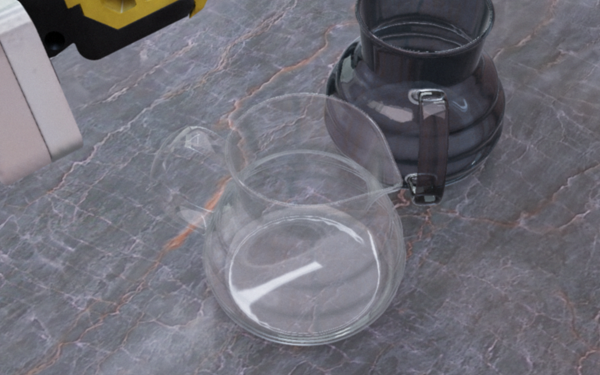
<question>What's the z-distance of the clear glass pitcher near x=293, y=241 from the camera?
[1] 195 mm [2] 852 mm [3] 319 mm [4] 521 mm</question>
<answer>4</answer>
<question>Depth check: is pixel x=194, y=82 in front of pixel x=60, y=0 from the camera's point of view?
[1] Yes [2] No</question>
<answer>2</answer>
<question>How far into the scene is pixel x=565, y=168, counting from the camera?
[1] 646 mm [2] 431 mm</question>
<answer>1</answer>
